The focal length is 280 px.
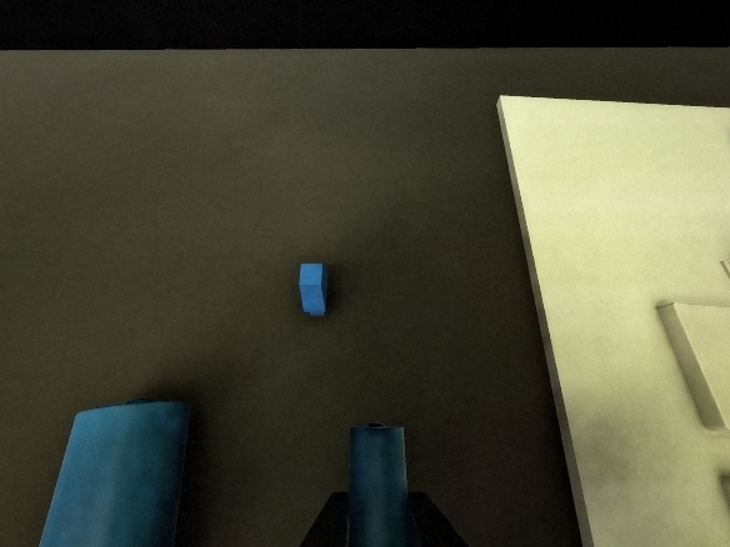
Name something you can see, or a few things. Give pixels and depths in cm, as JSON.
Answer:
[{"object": "small blue bar", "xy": [314, 294], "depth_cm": 11.8}, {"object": "large blue cylinder", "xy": [100, 473], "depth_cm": 7.9}]

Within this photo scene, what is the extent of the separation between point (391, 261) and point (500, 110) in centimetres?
14.8

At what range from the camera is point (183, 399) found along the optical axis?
0.12m

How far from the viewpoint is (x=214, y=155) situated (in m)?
0.18

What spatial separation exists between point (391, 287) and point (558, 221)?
0.10 metres

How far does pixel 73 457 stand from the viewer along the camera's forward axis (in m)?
0.08

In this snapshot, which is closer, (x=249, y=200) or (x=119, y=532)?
(x=119, y=532)

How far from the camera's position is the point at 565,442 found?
0.364 ft

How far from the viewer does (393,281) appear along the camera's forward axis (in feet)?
0.47

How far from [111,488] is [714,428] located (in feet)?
0.67

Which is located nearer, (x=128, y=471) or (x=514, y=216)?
(x=128, y=471)

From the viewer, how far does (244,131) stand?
0.645 feet

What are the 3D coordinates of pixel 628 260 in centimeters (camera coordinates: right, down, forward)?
(13.3, -0.7, 14.5)

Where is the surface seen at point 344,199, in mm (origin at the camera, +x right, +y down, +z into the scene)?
(-13, -45, 169)

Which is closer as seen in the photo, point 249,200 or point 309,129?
point 249,200

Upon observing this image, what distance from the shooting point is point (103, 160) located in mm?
182

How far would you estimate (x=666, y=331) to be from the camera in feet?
0.41

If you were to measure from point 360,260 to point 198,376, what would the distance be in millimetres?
93
